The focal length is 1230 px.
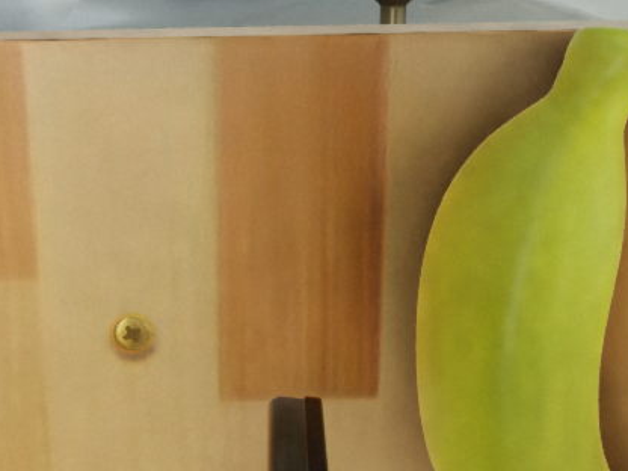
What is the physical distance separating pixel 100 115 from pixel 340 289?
52 millimetres

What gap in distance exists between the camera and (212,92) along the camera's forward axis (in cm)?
20.5

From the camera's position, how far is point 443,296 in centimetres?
19.7

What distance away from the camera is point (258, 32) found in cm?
20.7

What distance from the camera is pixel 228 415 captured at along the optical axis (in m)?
0.222

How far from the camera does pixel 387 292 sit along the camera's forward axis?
21.9 cm

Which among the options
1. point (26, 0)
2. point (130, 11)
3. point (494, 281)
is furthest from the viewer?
point (26, 0)

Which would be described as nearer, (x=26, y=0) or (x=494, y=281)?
(x=494, y=281)

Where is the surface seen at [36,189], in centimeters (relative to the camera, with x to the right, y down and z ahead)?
(-4.7, -0.8, 20.6)

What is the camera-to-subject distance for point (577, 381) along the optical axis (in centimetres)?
19.4

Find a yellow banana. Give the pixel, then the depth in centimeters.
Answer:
[530,369], 19.1 centimeters

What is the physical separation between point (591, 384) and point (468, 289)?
0.025 meters

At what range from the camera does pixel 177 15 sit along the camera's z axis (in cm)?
65.3

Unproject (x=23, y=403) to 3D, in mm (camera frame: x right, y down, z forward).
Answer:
(-52, 30, 217)

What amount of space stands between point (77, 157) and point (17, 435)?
5.3cm

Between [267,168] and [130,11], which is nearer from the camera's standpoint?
[267,168]

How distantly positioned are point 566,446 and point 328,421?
0.047 metres

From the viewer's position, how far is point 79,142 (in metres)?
0.205
